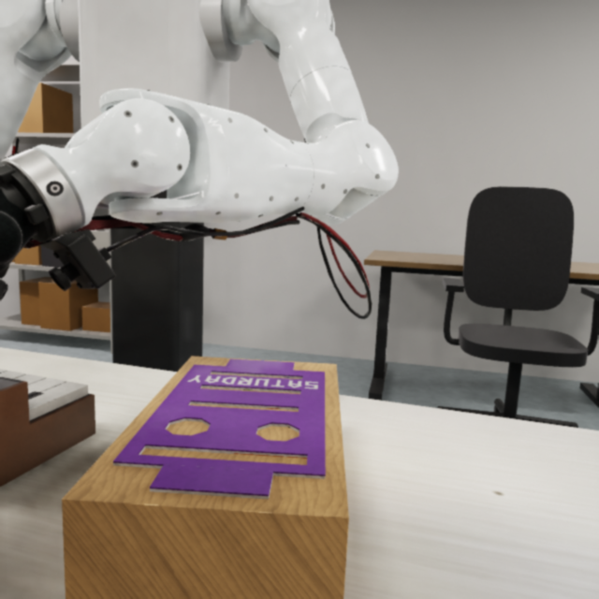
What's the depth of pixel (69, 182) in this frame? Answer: 386 mm.
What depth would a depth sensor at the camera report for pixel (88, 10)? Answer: 768 mm.
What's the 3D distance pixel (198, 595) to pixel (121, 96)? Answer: 369 mm.
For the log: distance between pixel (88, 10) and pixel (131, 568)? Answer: 783 mm.
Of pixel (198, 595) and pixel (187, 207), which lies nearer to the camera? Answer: Pixel (198, 595).
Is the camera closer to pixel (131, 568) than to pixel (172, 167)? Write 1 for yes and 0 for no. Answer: 1
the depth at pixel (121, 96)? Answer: 429 mm.
